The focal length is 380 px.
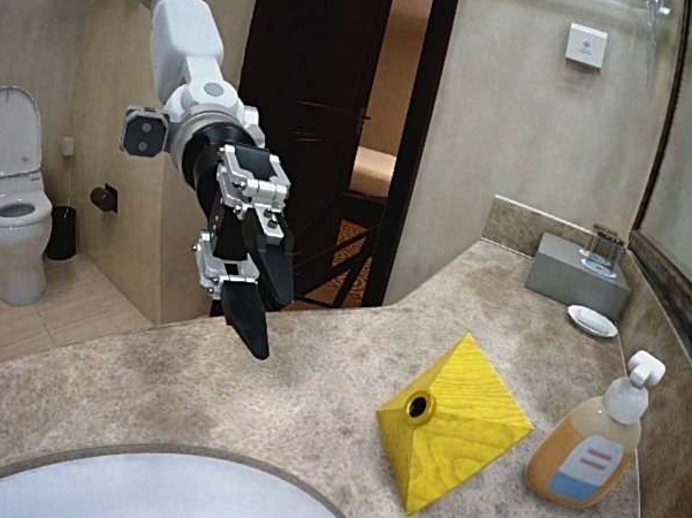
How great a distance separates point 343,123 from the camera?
188.8 cm

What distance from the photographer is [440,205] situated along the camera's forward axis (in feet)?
3.49

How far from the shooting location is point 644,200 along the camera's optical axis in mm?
661

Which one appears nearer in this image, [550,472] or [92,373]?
[550,472]

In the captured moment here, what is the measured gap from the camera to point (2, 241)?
1.12 meters

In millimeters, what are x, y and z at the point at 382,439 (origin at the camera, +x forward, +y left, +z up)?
(314, -32, -161)

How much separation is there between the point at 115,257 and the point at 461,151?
5.397 feet

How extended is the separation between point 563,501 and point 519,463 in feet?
0.20

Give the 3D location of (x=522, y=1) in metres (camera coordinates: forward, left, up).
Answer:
(0.774, -0.467, 0.684)

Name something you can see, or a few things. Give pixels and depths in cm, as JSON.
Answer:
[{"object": "white soap bar", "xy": [600, 320], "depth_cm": 59.5}, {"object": "yellow pyramid", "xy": [479, 423], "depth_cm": 23.5}, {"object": "cup", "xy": [606, 244], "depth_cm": 64.4}, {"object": "orange soap pump bottle", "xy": [561, 467], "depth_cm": 24.7}, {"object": "grey box", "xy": [568, 272], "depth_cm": 67.4}]

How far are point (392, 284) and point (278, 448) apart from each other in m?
0.96

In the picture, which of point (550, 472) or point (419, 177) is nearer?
point (550, 472)

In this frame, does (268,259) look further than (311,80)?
No

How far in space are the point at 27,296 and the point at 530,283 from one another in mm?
2025

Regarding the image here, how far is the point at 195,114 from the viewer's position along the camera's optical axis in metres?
0.31

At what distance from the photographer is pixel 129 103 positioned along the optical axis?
4.382 ft

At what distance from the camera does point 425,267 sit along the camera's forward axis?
113.8 centimetres

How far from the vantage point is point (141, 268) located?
1521 millimetres
